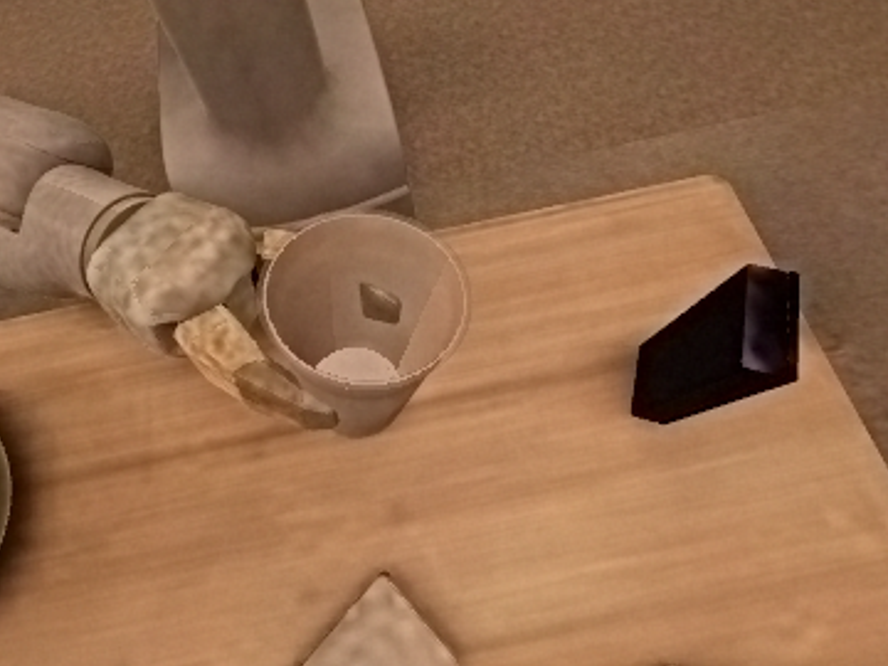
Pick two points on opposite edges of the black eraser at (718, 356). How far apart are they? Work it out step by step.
Actual span ≈ 5.8 cm
Edge pixels: (700, 301), (734, 401)
Apparent span = √((734 − 700)² + (401 − 301)²) = 106 px
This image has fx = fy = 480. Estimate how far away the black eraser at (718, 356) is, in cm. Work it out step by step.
Depth = focal length × actual span / apparent span = 480 × 5.8 / 106 = 26.3 cm
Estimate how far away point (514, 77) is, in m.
1.065
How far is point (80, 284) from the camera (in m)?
0.286
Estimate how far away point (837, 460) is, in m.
0.323
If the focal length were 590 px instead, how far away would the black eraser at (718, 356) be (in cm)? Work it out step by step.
Depth = focal length × actual span / apparent span = 590 × 5.8 / 106 = 32.3 cm
